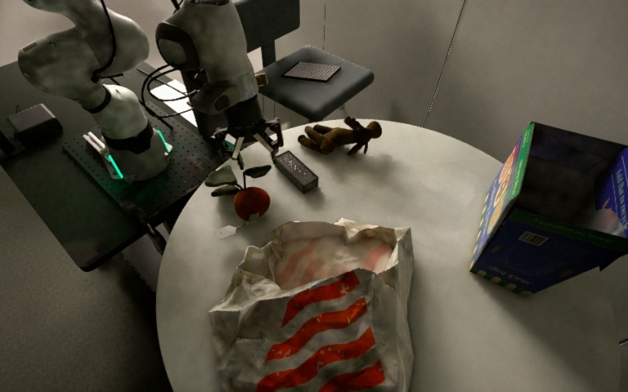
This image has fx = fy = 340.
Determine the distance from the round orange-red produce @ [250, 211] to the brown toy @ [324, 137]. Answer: 0.289m.
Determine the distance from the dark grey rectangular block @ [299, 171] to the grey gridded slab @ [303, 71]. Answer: 0.905m.
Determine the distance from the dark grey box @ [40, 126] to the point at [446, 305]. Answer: 1.237m.
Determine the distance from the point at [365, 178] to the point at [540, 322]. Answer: 0.464m.
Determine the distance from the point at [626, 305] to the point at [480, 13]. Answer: 0.962m.
